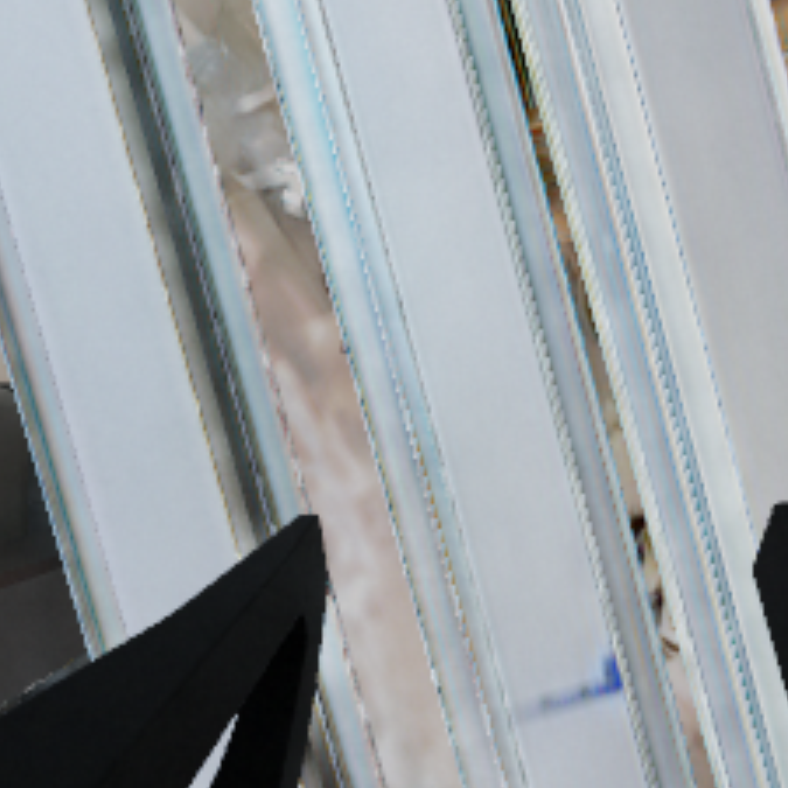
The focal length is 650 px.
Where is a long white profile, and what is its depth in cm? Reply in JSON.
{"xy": [358, 124], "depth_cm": 21.0}
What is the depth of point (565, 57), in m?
0.22
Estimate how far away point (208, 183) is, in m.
0.23
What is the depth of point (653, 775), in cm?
24.3
